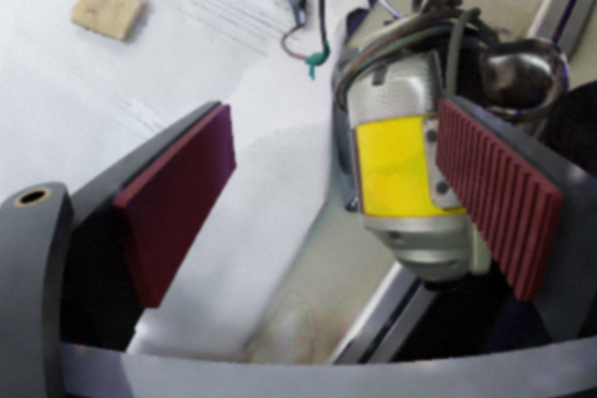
The separation between the fingertips and the black rounded lobe located at <510, 72> measures 12cm.
In the gripper's forward direction, the gap from the tips to the spot at pixel <226, 240> measures 33cm.
The vertical component of the spot at pixel <226, 240>'s offset from the gripper axis, in the wrist image, is 25cm down.
The forward distance from the fingertips along the gripper's pointing direction to the spot at pixel <298, 95> is 40cm.
The left/right displacement of the spot at pixel <491, 95> relative to the tool tip is 8cm to the right.
